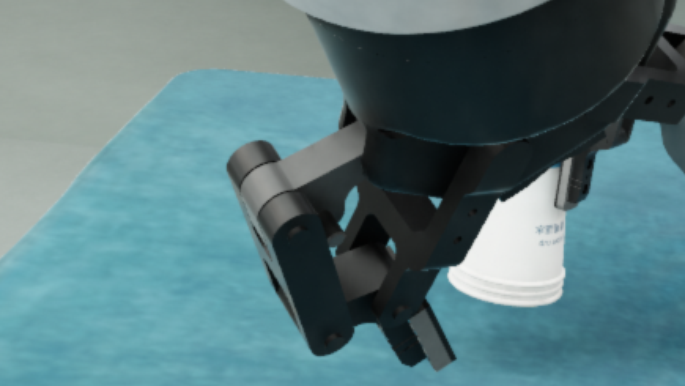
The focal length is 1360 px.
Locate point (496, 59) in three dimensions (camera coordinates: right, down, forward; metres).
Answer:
(0.028, -0.025, 0.248)

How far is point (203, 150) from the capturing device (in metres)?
1.21

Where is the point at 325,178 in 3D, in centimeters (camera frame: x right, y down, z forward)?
(-0.4, -0.3, 30.0)

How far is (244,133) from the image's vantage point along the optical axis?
1251 mm

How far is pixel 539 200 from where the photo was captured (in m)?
0.82

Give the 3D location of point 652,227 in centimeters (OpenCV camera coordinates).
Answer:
(24.9, 2.8, 108.2)

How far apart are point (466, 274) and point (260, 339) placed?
0.15m

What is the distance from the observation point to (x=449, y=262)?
32.6cm

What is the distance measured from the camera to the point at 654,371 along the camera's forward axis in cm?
87.6

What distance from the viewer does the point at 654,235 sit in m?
1.07

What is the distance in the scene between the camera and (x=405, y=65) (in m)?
0.25

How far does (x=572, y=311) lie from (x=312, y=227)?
676mm

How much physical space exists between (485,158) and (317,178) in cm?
3.8

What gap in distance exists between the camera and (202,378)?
857 mm

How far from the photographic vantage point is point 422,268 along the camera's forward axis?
32.2 cm

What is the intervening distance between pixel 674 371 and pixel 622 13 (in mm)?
659
